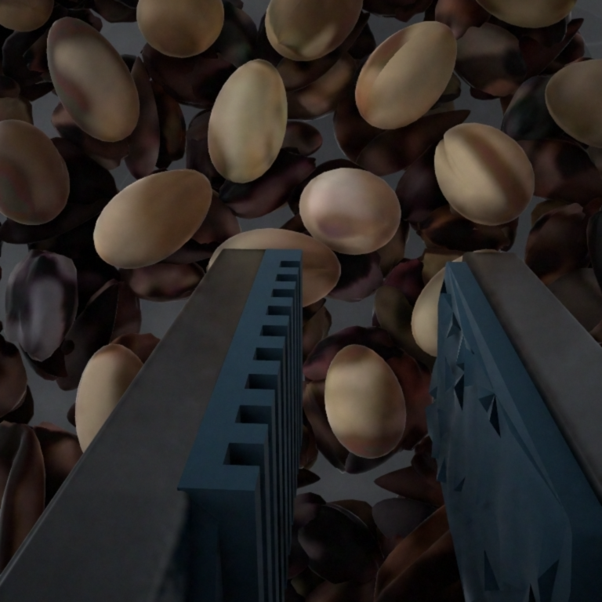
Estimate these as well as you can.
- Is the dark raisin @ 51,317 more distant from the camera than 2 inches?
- Yes.
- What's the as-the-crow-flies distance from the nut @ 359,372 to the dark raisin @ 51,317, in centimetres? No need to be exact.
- About 5 centimetres.
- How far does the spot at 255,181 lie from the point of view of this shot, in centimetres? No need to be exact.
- About 10 centimetres.
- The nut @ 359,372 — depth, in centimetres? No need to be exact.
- About 9 centimetres.
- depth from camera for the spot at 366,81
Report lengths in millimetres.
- About 96 millimetres.
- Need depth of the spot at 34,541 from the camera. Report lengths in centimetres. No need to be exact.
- About 3 centimetres.
